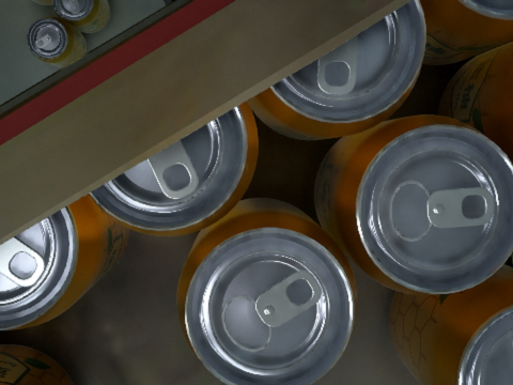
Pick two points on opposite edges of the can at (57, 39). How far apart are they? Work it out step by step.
True span: about 6.2 cm
Opposite edges: (44, 61), (67, 24)
Span in pixels = sqrt((67 - 44)^2 + (61 - 24)^2) = 44 px
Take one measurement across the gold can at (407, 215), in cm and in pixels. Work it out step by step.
True span: about 6.2 cm
Opposite edges: (357, 266), (486, 137)
Span in pixels = sqrt((486 - 357)^2 + (266 - 137)^2) = 182 px
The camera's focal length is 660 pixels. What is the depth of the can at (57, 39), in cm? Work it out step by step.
Depth = focal length * true span / span in pixels = 660 * 6.2 / 44 = 93.0 cm
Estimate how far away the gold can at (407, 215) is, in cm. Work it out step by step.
Depth = focal length * true span / span in pixels = 660 * 6.2 / 182 = 22.5 cm
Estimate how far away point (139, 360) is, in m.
0.315
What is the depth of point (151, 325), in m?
0.314
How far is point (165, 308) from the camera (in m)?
0.314
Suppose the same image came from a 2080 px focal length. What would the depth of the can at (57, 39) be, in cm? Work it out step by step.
Depth = focal length * true span / span in pixels = 2080 * 6.2 / 44 = 293.1 cm
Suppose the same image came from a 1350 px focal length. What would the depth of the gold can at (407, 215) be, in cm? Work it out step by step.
Depth = focal length * true span / span in pixels = 1350 * 6.2 / 182 = 46.0 cm
